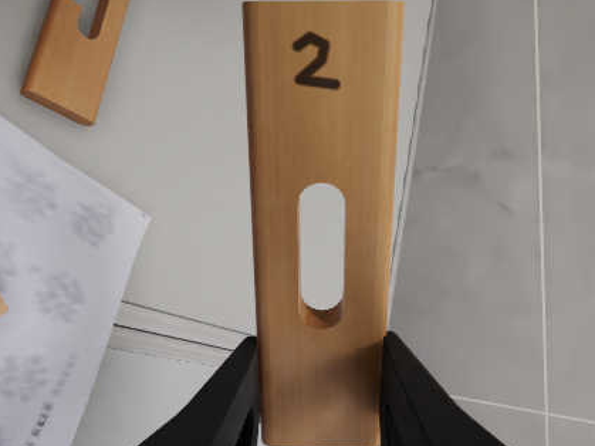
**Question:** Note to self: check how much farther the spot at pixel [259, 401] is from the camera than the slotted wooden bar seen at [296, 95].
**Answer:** ~0.9 inches

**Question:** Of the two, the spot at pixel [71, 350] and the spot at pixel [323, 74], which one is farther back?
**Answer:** The spot at pixel [71, 350]

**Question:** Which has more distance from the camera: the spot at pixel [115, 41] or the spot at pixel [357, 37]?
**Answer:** The spot at pixel [115, 41]

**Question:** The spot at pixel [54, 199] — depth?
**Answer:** ~7.6 inches

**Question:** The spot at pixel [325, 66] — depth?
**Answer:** ~3.4 inches

